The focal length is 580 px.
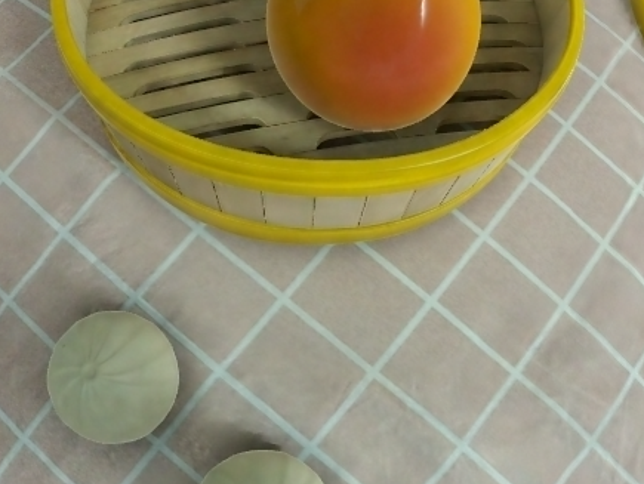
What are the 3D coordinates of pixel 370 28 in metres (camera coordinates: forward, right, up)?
(0.172, 0.015, 0.066)

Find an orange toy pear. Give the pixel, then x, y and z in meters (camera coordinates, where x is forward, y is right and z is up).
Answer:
(394, 0), at (0.167, 0.022, 0.074)

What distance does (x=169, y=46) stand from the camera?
24.1 cm

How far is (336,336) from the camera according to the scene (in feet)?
0.767

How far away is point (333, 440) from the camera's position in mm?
219

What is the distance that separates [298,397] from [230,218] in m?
0.076

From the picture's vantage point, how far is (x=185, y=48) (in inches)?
9.50

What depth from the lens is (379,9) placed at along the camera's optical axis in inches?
6.64

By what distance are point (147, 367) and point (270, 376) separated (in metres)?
0.052

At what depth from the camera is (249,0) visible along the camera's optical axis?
0.250 meters

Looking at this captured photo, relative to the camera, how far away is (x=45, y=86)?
26.4cm

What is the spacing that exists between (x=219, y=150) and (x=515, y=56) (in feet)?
0.485

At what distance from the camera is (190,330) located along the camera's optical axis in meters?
0.229

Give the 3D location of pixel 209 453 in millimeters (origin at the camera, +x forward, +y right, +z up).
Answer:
(217, -45, -83)
